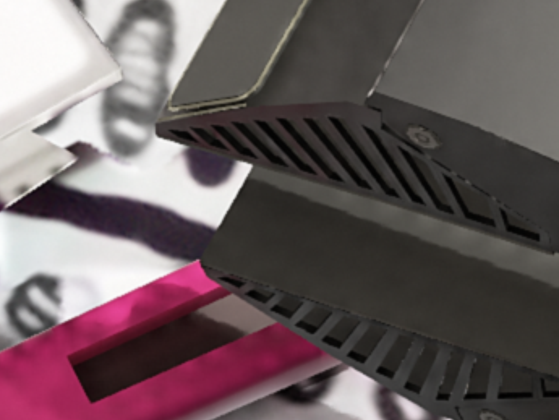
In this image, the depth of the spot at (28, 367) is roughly 28.0 inches.
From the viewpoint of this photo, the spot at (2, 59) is 26.6 inches away.
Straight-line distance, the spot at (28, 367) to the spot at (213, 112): 3.9 inches.
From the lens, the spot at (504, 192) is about 23.9 inches away.
